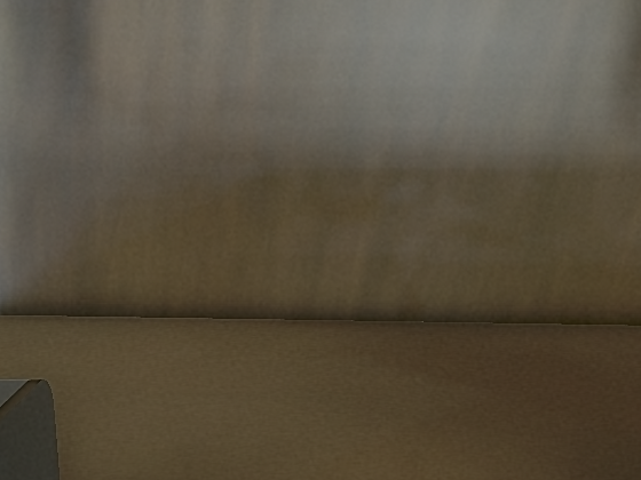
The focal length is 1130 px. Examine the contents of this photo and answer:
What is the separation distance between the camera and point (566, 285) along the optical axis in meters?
0.211

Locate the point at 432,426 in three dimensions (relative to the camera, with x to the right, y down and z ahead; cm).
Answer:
(1.8, 3.1, 18.6)

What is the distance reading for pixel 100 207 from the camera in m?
0.210

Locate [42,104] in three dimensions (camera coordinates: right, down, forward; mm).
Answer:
(-48, -23, 201)

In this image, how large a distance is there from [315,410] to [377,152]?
0.047m

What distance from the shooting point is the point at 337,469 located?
0.178 m

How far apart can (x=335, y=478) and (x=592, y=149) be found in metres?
0.074

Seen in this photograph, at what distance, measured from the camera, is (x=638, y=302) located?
21.2cm

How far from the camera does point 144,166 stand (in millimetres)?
206

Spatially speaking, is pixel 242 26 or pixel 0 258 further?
pixel 0 258

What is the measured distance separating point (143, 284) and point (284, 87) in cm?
4.8

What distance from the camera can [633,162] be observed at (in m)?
0.199

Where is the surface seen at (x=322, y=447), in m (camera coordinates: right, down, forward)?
(0.000, 0.034, 0.182)

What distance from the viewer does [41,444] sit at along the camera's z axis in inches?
5.82

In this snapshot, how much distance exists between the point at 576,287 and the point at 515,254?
14mm

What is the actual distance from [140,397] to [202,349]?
0.056 ft

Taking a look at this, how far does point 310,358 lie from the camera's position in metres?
0.205

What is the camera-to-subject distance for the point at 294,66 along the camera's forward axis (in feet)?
0.640

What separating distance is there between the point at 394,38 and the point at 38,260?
0.079 metres
